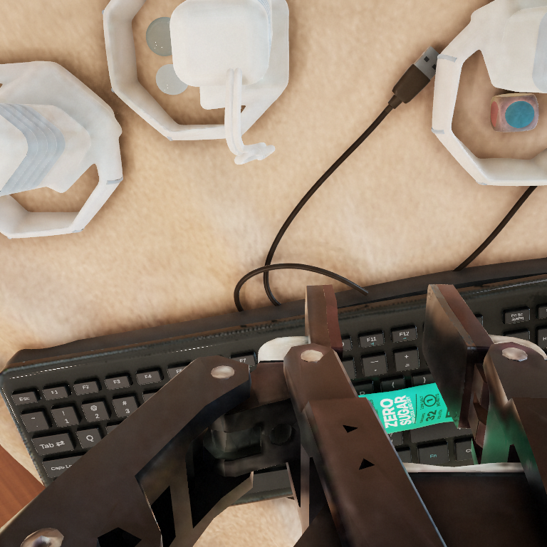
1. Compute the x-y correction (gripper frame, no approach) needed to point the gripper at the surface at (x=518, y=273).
11.3 cm right, 5.6 cm down
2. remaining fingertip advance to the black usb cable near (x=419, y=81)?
18.1 cm
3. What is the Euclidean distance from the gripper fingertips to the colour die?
19.7 cm
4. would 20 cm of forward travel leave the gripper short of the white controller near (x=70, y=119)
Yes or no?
no
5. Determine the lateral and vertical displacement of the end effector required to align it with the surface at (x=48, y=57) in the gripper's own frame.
15.0 cm left, 6.1 cm up
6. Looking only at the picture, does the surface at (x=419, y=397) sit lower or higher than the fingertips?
lower
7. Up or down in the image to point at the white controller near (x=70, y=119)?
up
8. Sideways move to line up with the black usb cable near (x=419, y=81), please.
4.9 cm right
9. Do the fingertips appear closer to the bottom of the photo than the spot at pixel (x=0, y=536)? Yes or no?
no
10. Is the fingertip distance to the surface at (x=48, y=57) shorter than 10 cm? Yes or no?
no
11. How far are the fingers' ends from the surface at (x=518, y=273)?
21.2 cm
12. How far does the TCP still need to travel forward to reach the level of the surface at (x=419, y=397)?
15.2 cm
